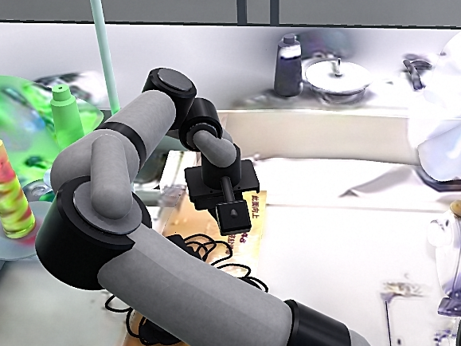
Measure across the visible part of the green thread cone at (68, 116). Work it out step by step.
Real span ≈ 3.8 cm
Edges: (53, 119), (79, 115)
Span in the image = √((79 - 53)² + (119 - 115)²) = 26 px
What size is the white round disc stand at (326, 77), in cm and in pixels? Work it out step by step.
Real span ≈ 16.3 cm
Edges: (305, 70), (365, 90)
Span in the image = √((365 - 305)² + (90 - 70)²) = 63 px
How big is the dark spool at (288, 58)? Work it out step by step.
Real span ≈ 15.4 cm
Edges: (288, 34), (288, 97)
Span in the image = 97 - 34 = 63 px
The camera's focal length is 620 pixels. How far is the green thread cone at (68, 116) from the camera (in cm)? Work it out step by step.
Depth = focal length · real span / span in the image = 620 · 3.8 / 26 = 90.6 cm
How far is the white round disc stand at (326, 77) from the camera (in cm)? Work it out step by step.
Depth = focal length · real span / span in the image = 620 · 16.3 / 63 = 160.4 cm
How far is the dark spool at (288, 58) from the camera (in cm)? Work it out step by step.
Depth = focal length · real span / span in the image = 620 · 15.4 / 63 = 151.6 cm
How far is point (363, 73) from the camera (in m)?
1.580
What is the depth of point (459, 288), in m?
0.819
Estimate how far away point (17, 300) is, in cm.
104.8
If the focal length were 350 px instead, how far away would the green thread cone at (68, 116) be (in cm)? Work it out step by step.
Depth = focal length · real span / span in the image = 350 · 3.8 / 26 = 51.2 cm
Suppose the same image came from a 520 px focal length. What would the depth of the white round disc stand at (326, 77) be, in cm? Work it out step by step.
Depth = focal length · real span / span in the image = 520 · 16.3 / 63 = 134.5 cm
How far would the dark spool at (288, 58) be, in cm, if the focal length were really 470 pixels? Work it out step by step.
Depth = focal length · real span / span in the image = 470 · 15.4 / 63 = 114.9 cm
